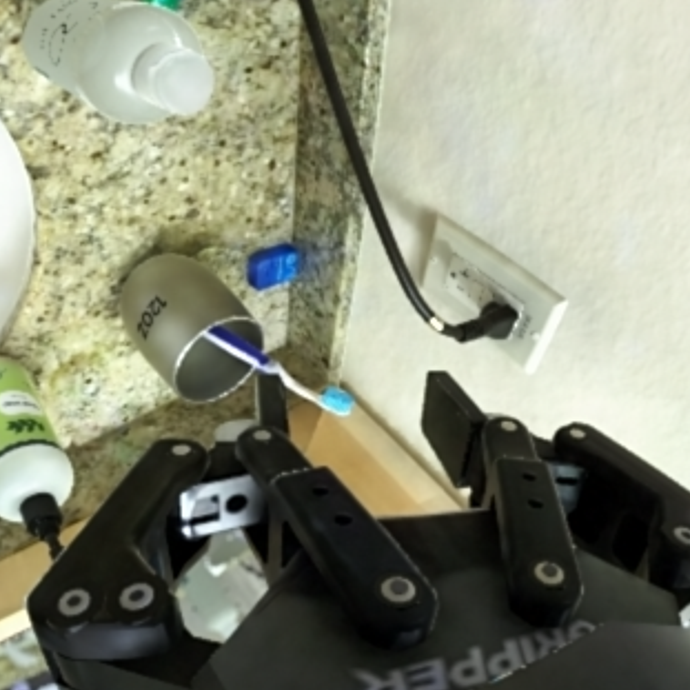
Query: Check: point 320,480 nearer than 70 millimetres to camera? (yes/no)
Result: no
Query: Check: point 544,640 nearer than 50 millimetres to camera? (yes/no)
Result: no
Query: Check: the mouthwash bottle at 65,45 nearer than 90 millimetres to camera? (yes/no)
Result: no
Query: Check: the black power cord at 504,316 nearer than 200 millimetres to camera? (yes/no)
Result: no
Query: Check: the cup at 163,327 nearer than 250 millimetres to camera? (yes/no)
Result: no
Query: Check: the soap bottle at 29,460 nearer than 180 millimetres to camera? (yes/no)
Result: no
